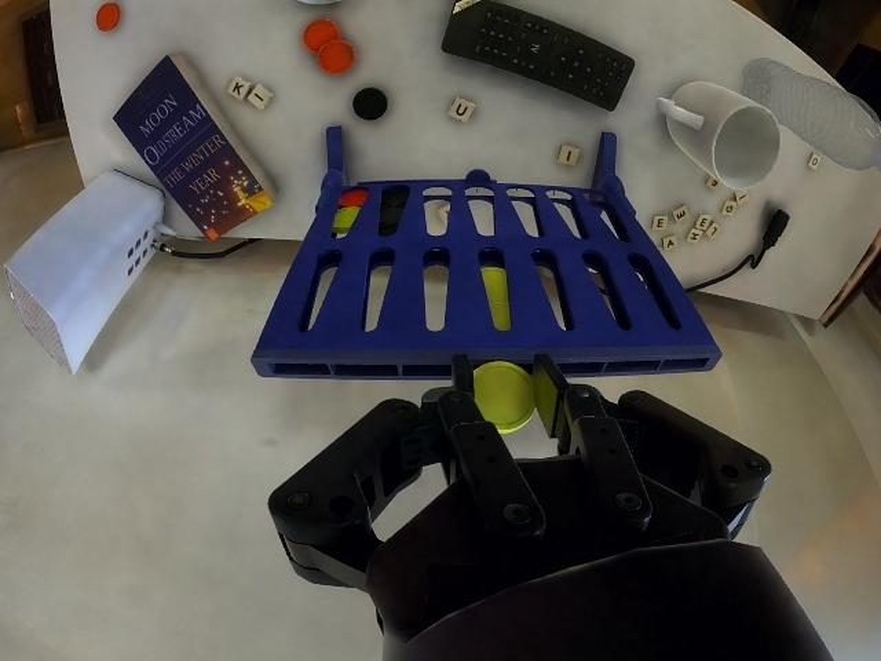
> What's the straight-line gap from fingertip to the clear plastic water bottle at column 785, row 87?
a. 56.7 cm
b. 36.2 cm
b. 36.2 cm
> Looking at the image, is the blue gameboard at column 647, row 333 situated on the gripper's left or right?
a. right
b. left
a. right
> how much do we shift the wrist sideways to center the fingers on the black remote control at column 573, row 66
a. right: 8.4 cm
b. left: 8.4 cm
a. right: 8.4 cm
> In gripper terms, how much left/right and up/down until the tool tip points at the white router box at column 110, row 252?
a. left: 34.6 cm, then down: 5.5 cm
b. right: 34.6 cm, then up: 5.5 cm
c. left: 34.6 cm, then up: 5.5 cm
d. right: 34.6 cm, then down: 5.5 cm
c. left: 34.6 cm, then up: 5.5 cm
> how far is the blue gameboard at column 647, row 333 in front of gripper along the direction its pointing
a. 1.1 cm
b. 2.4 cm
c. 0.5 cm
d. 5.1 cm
b. 2.4 cm
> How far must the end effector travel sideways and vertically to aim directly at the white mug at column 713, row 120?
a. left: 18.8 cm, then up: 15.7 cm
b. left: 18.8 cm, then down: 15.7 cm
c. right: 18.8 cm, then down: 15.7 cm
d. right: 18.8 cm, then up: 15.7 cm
d. right: 18.8 cm, then up: 15.7 cm
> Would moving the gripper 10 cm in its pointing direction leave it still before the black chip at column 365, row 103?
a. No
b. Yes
b. Yes
